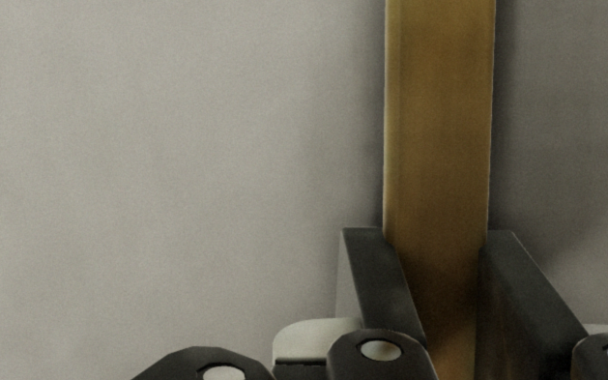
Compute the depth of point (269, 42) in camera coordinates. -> around 17.4cm
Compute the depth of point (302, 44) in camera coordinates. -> around 17.4cm
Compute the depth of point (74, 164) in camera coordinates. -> around 17.6cm
